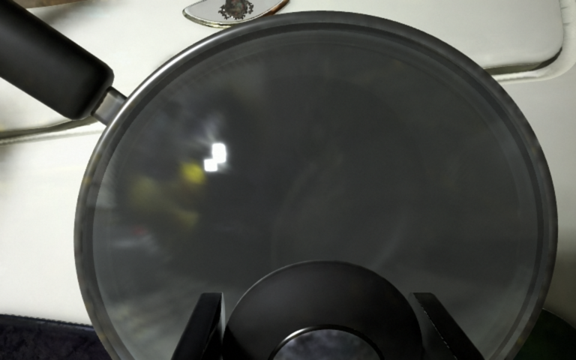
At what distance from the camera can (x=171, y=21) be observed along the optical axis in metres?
0.28

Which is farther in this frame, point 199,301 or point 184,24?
point 184,24

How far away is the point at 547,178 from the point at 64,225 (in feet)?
1.04

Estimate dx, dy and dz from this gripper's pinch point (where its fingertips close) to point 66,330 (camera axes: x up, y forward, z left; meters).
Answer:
(-0.086, 0.169, 0.198)

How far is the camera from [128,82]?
0.862 ft

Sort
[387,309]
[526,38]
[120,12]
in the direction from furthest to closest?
[120,12], [526,38], [387,309]

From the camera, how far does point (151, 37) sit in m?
0.28

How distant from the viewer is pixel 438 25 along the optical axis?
0.26 meters

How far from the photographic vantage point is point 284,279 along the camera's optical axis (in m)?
0.08

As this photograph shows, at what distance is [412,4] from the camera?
0.27 metres

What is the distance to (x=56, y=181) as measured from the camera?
0.26 metres

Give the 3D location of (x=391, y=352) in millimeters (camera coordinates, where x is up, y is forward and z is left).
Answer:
(-42, 79, -26)

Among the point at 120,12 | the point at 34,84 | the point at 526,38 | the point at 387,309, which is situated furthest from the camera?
the point at 120,12

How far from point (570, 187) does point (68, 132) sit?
41.2 cm

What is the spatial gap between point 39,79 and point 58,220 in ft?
0.60

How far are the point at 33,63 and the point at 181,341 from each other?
0.12 m

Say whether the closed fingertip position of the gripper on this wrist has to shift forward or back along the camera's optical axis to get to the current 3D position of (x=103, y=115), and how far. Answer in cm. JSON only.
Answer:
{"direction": "forward", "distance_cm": 3.0}

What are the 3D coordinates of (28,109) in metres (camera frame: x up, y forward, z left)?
(0.058, 0.264, 0.214)

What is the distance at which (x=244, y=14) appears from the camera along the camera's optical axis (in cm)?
27.5

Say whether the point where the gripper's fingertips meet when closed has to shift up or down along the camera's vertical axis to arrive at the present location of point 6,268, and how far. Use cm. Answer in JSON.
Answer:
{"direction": "down", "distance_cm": 3.2}

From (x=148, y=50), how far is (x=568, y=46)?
345 mm

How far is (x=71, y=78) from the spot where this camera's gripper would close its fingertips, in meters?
0.12

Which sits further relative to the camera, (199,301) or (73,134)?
(73,134)

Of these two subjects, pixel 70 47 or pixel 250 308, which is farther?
pixel 70 47

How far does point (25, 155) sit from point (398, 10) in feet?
1.07

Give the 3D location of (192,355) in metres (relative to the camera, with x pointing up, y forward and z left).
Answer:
(-0.039, 0.071, 0.021)

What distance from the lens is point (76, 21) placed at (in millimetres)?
287
